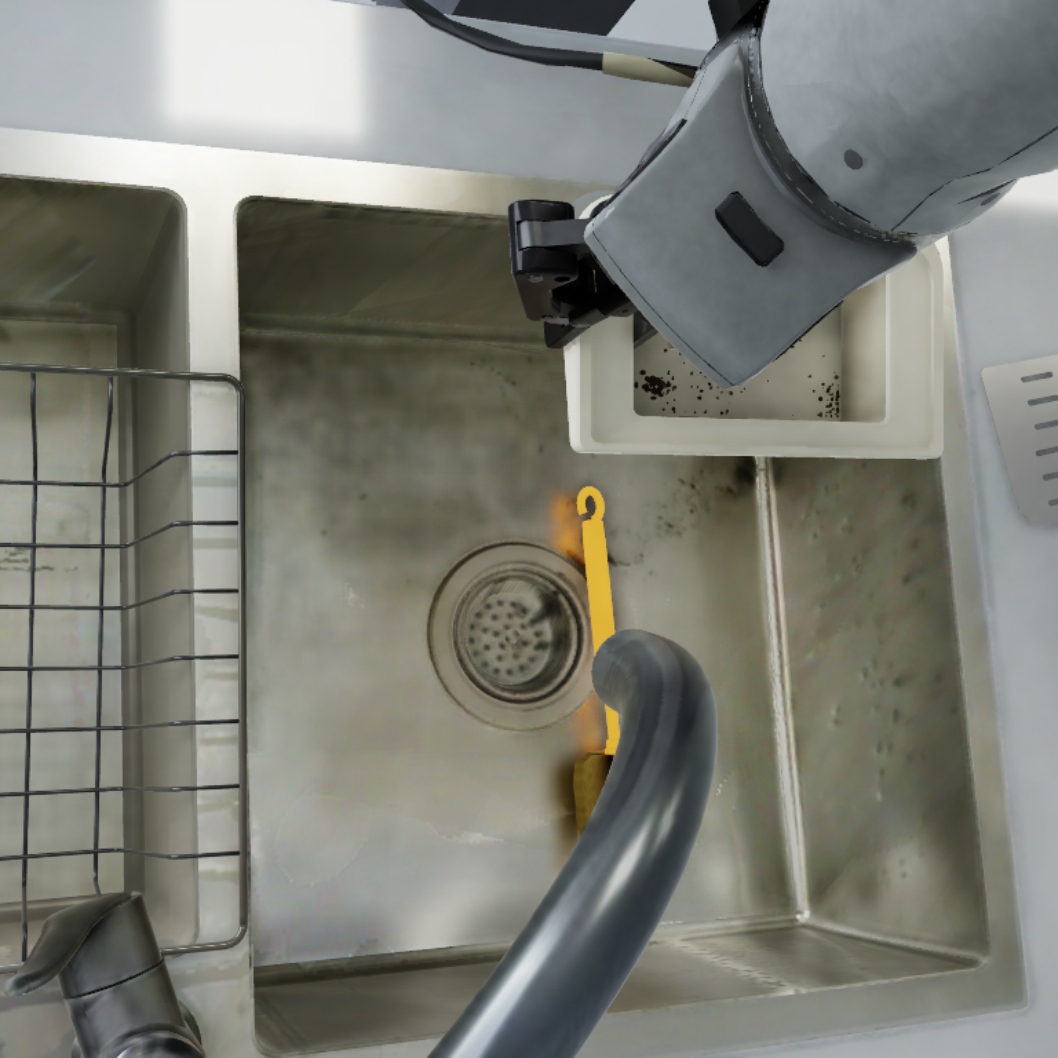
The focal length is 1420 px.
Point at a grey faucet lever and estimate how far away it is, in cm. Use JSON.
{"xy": [104, 942], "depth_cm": 51.2}
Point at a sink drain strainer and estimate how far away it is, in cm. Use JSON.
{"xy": [536, 650], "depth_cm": 87.2}
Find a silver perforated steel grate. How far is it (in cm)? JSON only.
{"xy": [1032, 488], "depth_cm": 78.3}
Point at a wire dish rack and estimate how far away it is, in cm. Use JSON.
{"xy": [244, 919], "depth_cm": 59.6}
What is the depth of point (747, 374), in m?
0.399
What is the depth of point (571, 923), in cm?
28.0
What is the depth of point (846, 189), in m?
0.381
